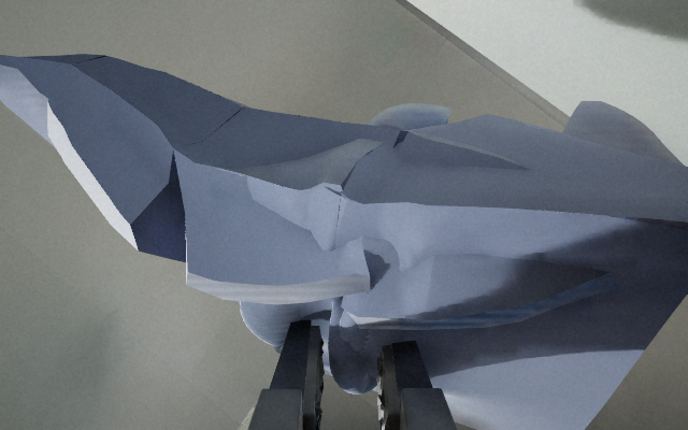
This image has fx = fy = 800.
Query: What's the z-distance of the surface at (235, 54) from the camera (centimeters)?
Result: Depth: 65.4 centimeters.
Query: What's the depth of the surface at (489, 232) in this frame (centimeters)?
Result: Somewhere near 14.8 centimeters.
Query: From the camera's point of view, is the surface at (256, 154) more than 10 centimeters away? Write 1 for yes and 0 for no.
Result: 1
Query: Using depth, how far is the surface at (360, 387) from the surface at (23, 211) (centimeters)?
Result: Approximately 49.2 centimeters.
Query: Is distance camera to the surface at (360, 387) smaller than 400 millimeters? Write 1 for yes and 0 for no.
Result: 1
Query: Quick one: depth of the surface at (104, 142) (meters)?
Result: I'd say 0.189 meters.
